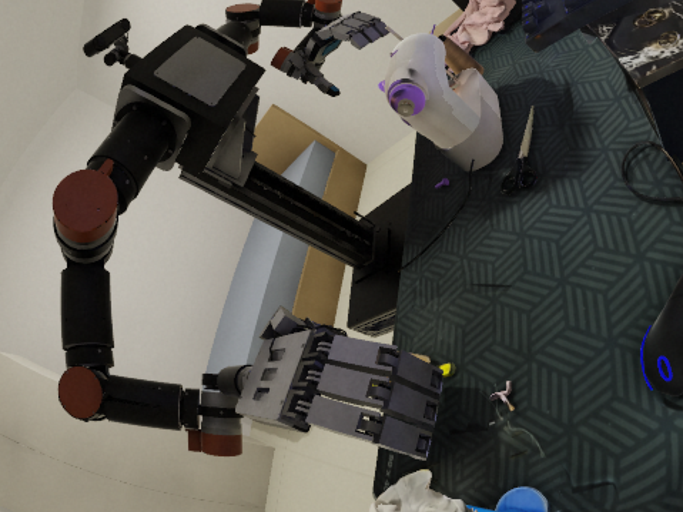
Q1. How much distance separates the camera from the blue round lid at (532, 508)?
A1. around 20.0 centimeters

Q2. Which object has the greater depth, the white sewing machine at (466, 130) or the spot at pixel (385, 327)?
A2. the spot at pixel (385, 327)

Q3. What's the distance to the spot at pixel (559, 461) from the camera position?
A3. around 21.1 centimeters

